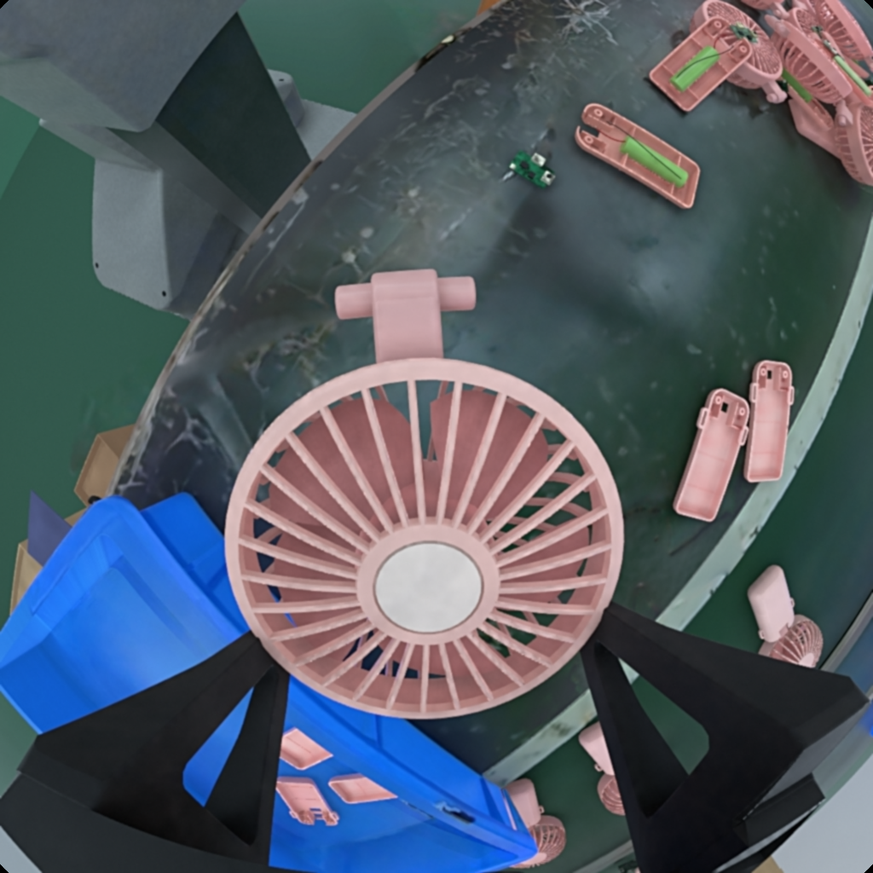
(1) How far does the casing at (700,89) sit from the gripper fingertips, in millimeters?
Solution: About 392 millimeters from the casing at (700,89).
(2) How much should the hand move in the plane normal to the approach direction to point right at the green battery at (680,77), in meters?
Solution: It's 0.193 meters right and 0.275 meters up.
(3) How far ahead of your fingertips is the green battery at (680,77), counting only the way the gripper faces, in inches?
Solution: Still 6.8 inches.
